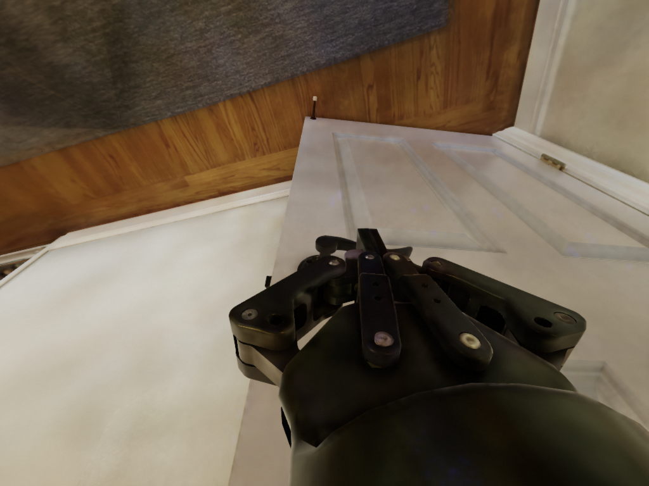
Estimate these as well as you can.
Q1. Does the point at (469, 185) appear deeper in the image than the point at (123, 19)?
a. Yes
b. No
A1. b

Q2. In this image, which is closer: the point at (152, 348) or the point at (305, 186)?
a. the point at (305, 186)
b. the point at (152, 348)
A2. a

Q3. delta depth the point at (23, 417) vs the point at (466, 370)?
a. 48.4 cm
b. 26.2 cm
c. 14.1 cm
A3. a

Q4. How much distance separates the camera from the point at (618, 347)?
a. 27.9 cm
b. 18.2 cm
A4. a

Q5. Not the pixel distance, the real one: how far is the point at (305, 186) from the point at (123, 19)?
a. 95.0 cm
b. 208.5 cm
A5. a

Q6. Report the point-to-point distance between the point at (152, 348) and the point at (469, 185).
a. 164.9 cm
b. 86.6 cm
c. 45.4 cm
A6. b

